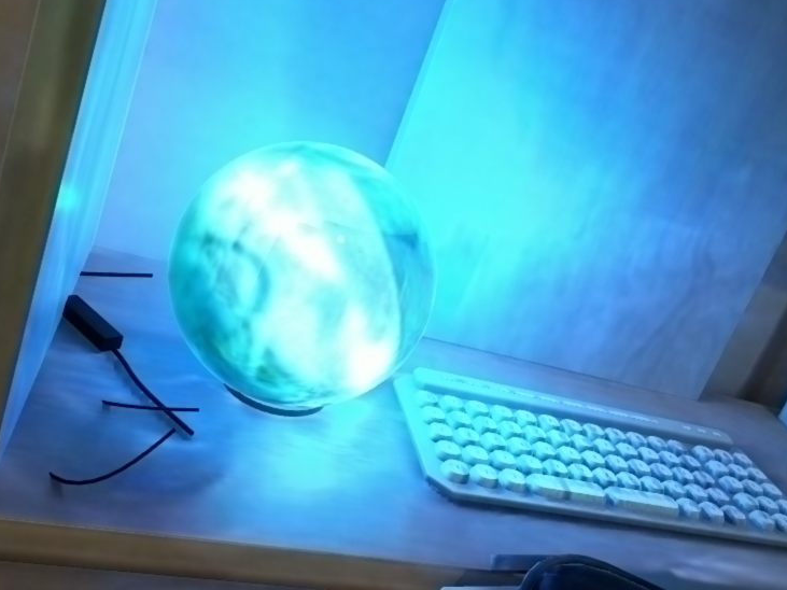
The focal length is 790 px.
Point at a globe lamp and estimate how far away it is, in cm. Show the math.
Position in the image: (293, 299)
Opposite edges: (207, 179), (396, 369)
Span in pixels = sqrt((396 - 207)**2 + (369 - 179)**2) = 268 px
Physical span ~ 13.5 cm
Depth = focal length * physical span / span in pixels = 790 * 13.5 / 268 = 39.8 cm
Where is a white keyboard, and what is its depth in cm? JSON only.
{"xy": [654, 486], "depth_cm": 47.6}
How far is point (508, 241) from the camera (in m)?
0.56
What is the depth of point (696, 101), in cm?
55.9
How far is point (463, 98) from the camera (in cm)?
51.5
